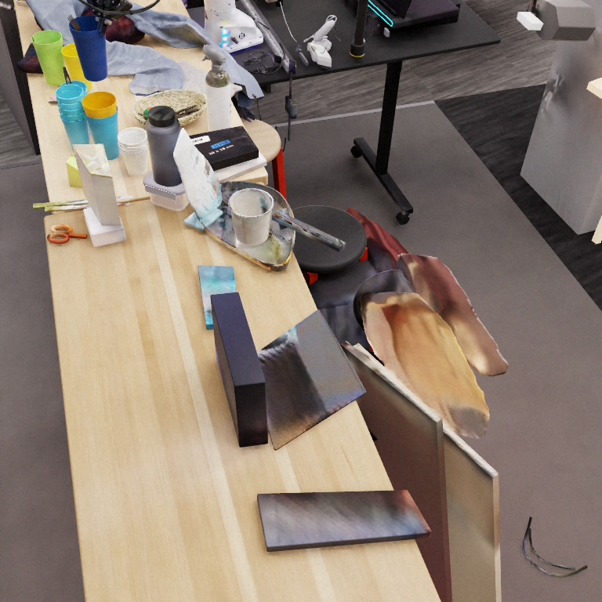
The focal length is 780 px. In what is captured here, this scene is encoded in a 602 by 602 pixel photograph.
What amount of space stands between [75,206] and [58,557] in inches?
43.37

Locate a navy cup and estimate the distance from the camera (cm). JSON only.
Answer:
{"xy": [96, 54], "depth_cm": 203.4}

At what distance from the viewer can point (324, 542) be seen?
1.408 meters

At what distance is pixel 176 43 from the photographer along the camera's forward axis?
265.6 centimetres

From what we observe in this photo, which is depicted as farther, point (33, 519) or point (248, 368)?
point (33, 519)

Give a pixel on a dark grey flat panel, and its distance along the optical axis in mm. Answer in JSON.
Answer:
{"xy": [312, 388], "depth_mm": 1667}

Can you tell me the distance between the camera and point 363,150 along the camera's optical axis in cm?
377.2

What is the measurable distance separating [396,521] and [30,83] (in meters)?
1.834

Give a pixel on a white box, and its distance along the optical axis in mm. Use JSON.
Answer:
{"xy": [96, 186], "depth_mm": 1853}

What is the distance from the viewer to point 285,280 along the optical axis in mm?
1898

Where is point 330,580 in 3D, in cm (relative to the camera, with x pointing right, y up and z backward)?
(5.2, -49.7, -138.0)

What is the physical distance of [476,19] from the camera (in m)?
3.098

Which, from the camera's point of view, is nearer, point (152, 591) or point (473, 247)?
point (152, 591)

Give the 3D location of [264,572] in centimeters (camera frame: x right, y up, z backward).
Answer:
(-6.5, -48.5, -138.6)

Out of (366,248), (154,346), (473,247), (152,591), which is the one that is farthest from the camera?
(473,247)

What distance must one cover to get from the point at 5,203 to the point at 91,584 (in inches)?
102.72

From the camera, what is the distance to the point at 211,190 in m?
1.992

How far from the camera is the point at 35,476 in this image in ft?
8.480

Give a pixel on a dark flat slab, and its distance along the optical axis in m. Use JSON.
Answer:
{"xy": [297, 524], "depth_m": 1.428}

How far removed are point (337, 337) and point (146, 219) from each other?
596 millimetres

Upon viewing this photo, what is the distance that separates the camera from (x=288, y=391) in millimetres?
1659
